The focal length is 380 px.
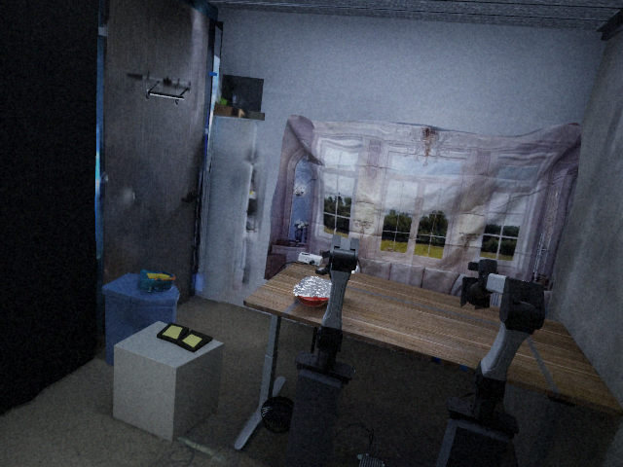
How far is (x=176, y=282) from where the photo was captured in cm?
322.1

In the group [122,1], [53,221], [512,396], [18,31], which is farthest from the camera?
[512,396]

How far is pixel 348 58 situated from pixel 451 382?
246.5cm

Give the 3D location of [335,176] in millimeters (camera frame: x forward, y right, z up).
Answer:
(2128, 134, 320)

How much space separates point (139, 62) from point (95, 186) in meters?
0.817

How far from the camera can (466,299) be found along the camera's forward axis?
4.586ft

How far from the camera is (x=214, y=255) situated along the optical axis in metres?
3.414

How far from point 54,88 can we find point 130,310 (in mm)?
1254

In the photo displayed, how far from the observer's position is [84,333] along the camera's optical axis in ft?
7.550

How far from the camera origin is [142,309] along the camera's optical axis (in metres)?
2.240

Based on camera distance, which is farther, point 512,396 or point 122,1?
point 512,396

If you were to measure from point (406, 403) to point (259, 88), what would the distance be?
251.8 cm

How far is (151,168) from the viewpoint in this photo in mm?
2639

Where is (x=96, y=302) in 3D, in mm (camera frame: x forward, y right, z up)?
(2394, -1356, -434)

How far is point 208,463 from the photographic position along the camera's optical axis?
183.1 cm

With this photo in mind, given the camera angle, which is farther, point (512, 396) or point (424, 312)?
point (512, 396)

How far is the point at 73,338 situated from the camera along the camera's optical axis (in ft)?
7.308
